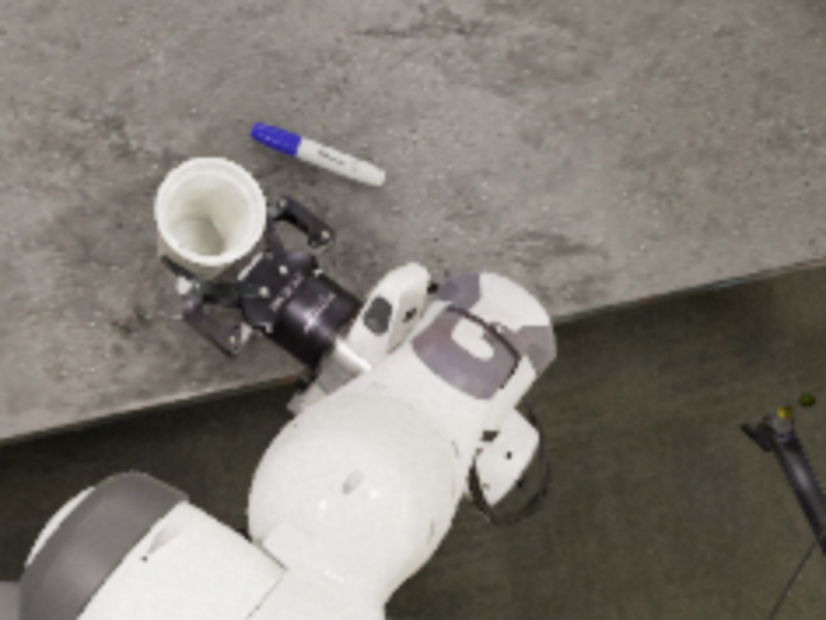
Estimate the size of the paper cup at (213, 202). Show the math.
Real span ≈ 9.5 cm
Edges: (183, 265), (234, 162)
Span in the image = √((234 - 183)² + (265 - 162)²) = 115 px
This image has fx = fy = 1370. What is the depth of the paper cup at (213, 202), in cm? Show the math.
Depth = focal length × real span / span in the image = 1370 × 9.5 / 115 = 113.2 cm
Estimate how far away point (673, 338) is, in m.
2.364
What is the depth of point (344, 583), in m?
0.689
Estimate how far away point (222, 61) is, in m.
1.382
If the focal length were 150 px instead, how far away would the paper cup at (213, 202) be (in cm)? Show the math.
Depth = focal length × real span / span in the image = 150 × 9.5 / 115 = 12.4 cm
